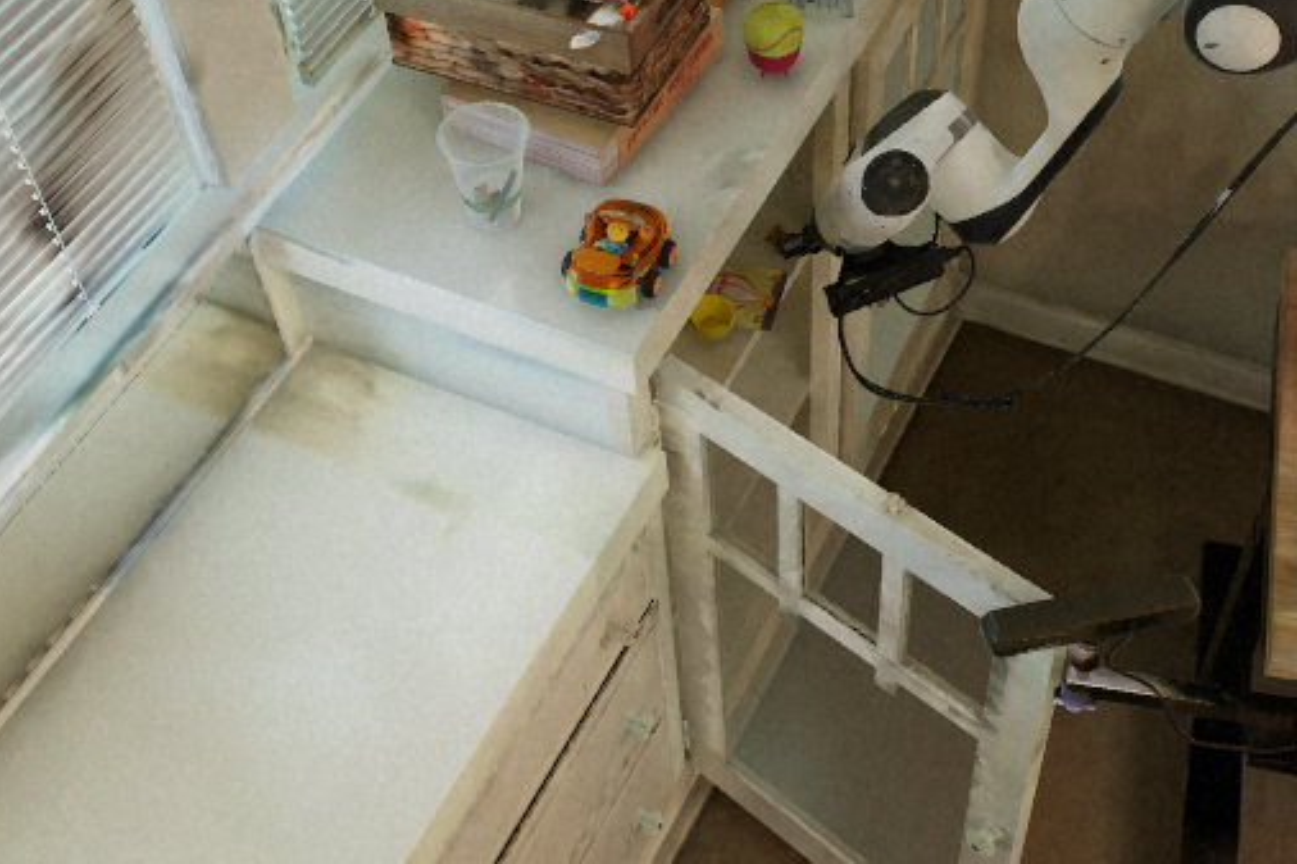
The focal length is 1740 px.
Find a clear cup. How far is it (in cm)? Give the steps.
Location: (472, 129)
Edges: (483, 103), (483, 230)
Apparent size = 230 - 103 = 127 px
True size ≈ 13.0 cm
Distance = focal length × true size / apparent size = 1740 × 13.0 / 127 = 178.1 cm
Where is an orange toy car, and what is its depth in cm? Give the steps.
Location: (603, 239)
Edges: (598, 304), (645, 203)
Apparent size = √((645 - 598)² + (304 - 203)²) = 111 px
True size ≈ 11.5 cm
Distance = focal length × true size / apparent size = 1740 × 11.5 / 111 = 180.3 cm
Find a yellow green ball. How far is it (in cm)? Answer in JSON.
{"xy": [770, 37], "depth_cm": 184.2}
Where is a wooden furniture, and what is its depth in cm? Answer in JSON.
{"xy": [647, 672], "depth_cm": 210.1}
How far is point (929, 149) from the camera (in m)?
1.799
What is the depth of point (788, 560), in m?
1.845
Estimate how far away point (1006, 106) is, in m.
2.673
